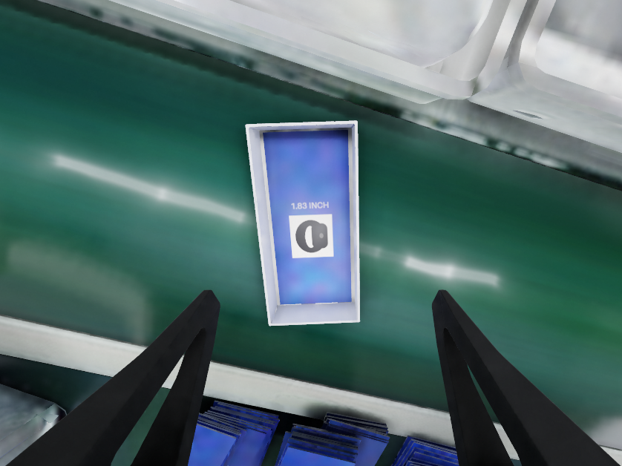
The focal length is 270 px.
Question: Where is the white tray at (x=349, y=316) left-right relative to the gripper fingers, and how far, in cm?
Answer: 1.5 cm to the right.

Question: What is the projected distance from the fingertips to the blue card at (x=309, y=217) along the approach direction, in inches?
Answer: 3.4 in from the fingertips.

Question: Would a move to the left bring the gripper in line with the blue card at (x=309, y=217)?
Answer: Yes

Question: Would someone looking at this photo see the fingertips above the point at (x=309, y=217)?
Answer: No.

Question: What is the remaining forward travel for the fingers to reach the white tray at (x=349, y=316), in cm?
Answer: Approximately 3.3 cm.

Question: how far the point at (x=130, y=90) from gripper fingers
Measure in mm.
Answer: I estimate 194 mm.

